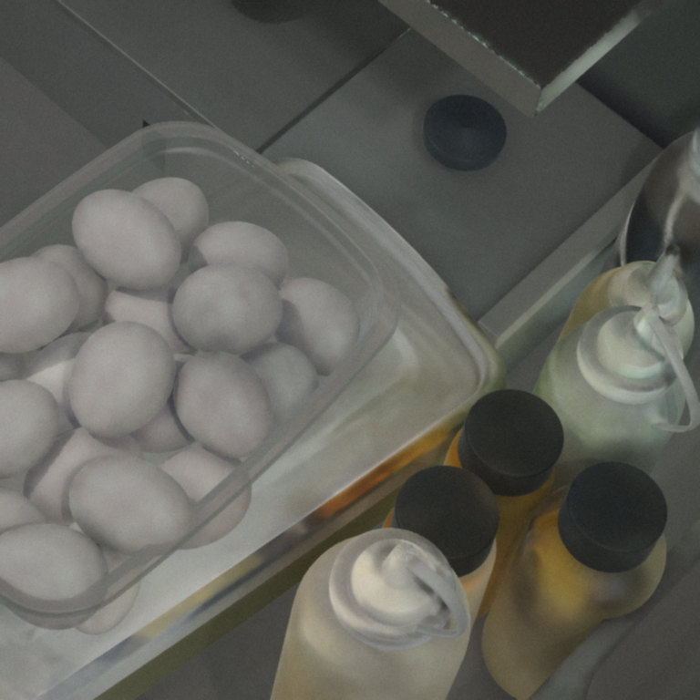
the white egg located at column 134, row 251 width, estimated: 2.2 in
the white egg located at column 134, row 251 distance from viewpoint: 37.6 in
